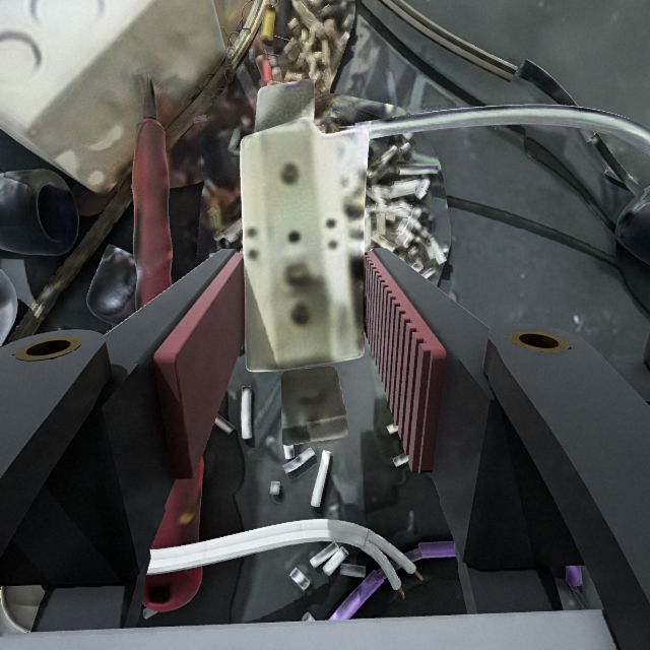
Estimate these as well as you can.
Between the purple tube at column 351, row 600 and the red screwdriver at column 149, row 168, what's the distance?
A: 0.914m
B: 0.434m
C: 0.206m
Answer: C
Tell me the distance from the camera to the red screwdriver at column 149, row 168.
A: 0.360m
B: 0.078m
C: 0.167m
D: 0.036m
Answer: C
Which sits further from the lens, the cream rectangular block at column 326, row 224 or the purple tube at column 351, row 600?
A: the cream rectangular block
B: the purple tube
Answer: B
